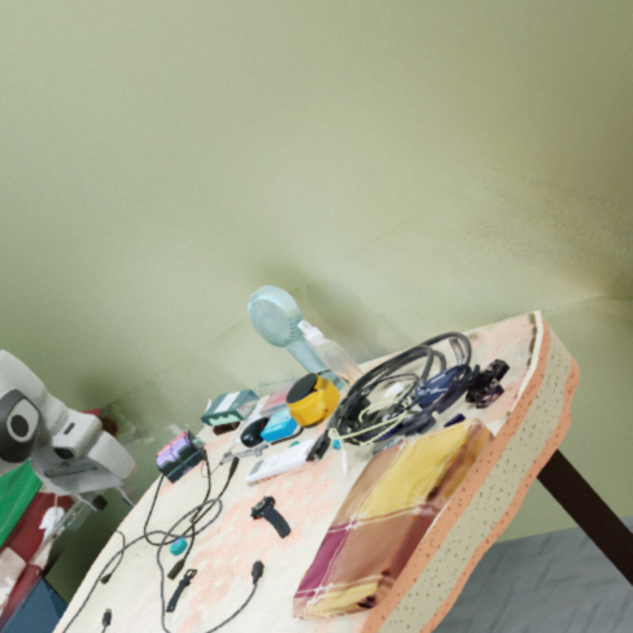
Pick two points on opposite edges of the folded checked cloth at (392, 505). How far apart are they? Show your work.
Real size ≈ 33.9 cm
Opposite edges: (315, 618), (447, 426)
Apparent size = √((447 − 315)² + (618 − 426)²) = 233 px
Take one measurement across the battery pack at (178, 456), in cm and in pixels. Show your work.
Real size ≈ 8.9 cm
Opposite edges: (160, 471), (200, 439)
Apparent size = √((200 − 160)² + (471 − 439)²) = 51 px
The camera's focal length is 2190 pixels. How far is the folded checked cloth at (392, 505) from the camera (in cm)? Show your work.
Depth = focal length × real size / apparent size = 2190 × 33.9 / 233 = 318.6 cm
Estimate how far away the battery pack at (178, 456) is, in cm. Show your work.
Depth = focal length × real size / apparent size = 2190 × 8.9 / 51 = 382.2 cm
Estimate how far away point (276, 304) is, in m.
3.512
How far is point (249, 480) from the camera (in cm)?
353.3
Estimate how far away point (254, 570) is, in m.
3.261
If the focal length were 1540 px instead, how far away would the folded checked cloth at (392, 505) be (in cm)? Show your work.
Depth = focal length × real size / apparent size = 1540 × 33.9 / 233 = 224.1 cm
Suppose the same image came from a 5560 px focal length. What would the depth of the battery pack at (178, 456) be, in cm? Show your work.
Depth = focal length × real size / apparent size = 5560 × 8.9 / 51 = 970.3 cm
